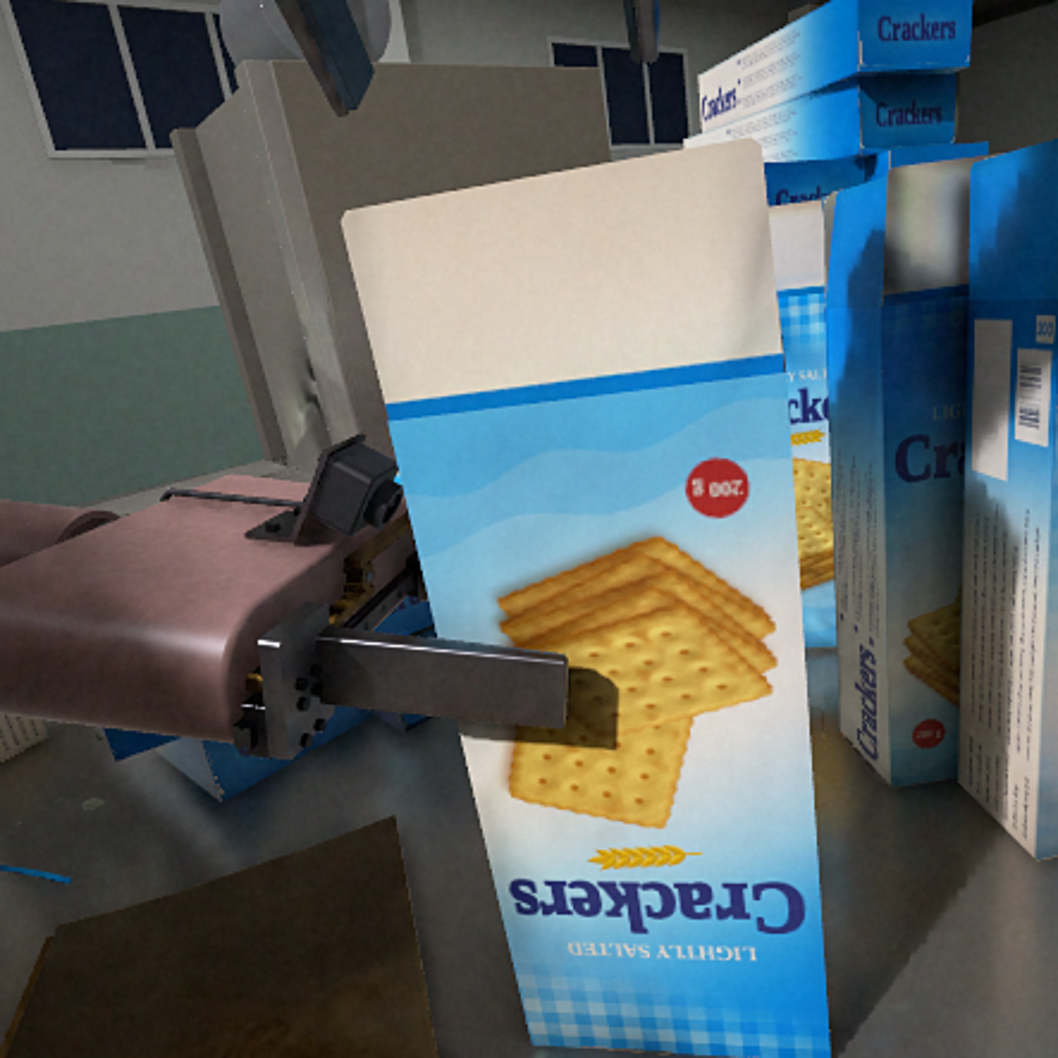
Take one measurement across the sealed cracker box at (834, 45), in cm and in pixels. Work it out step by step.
Real size: about 26.1 cm
Edge pixels: (697, 78), (971, 13)
Apparent size = sqrt((971 - 697)^2 + (78 - 13)^2) = 282 px
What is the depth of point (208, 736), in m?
0.218
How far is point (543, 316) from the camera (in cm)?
19.9
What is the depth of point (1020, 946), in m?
0.309
